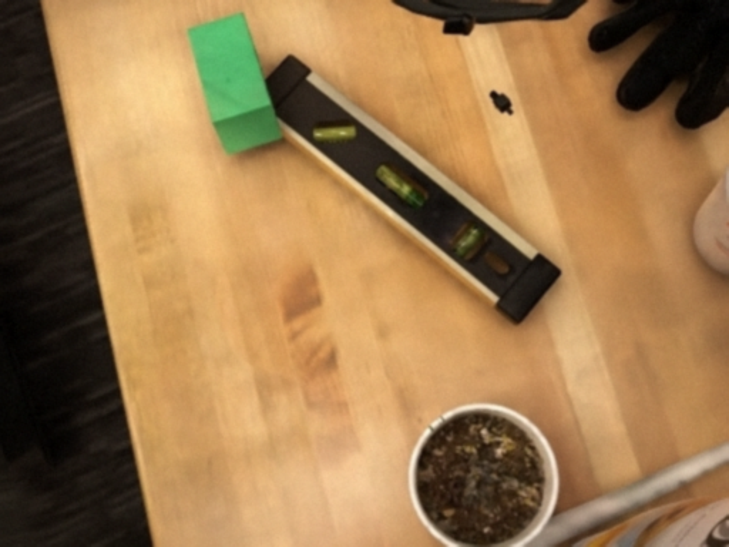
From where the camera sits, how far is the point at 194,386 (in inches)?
22.80

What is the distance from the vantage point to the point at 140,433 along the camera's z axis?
0.573 metres

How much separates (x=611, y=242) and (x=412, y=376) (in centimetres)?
15.2

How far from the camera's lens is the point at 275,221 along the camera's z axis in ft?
1.972

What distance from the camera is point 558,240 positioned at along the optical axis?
597mm

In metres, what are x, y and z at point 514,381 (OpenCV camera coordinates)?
(0.092, 0.066, 0.578)

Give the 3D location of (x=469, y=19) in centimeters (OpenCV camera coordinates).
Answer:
(3.5, -8.6, 31.9)

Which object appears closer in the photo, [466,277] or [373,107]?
[466,277]

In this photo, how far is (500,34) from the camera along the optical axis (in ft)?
2.057

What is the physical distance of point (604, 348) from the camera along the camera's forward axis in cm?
58.2

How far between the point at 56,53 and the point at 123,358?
0.689 feet

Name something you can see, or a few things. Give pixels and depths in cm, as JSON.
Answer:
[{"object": "green block", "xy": [247, 103], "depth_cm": 56.1}, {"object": "black torpedo level", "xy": [363, 138], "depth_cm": 59.6}]

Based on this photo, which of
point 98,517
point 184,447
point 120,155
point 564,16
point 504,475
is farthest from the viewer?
point 98,517

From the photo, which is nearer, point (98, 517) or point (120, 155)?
point (120, 155)

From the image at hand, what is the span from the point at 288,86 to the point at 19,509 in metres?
1.147

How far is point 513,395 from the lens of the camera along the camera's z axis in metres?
0.577

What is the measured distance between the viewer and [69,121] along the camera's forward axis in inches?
24.29

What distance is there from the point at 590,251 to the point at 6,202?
1266mm
